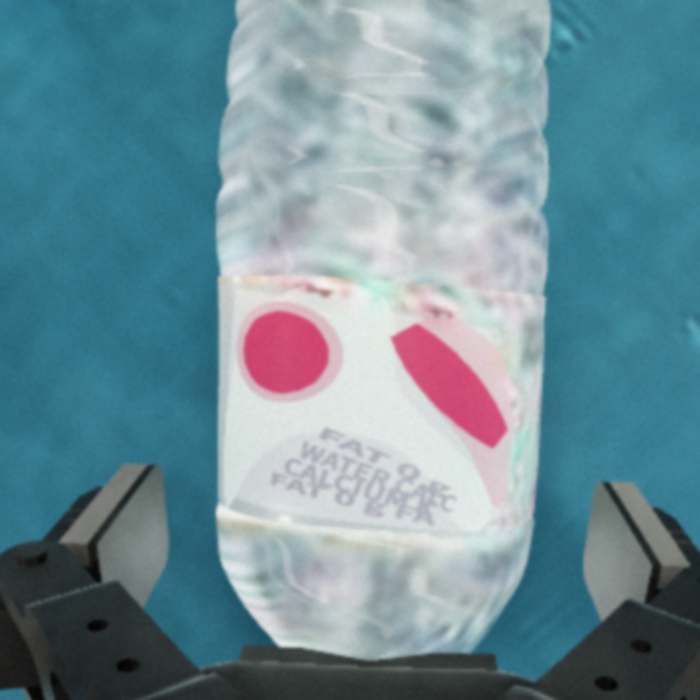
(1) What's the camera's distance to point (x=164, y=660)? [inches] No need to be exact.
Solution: 3
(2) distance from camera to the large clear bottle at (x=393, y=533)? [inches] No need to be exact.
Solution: 5
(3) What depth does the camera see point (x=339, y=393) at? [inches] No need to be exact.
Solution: 5
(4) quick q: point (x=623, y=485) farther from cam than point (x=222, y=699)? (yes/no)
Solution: yes
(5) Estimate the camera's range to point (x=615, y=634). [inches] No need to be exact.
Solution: 3
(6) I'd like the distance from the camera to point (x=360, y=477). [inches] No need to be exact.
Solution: 5
